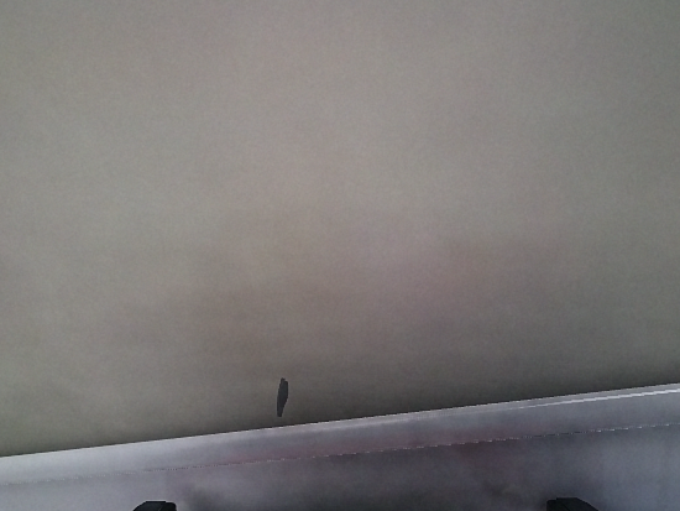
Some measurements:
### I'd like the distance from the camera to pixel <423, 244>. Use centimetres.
8.5 cm

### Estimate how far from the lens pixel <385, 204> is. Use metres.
0.081 m

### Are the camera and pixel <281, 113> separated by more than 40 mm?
Yep

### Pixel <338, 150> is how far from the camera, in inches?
3.0 in

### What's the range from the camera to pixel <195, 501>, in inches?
5.3 in

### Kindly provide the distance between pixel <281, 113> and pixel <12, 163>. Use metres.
0.040 m

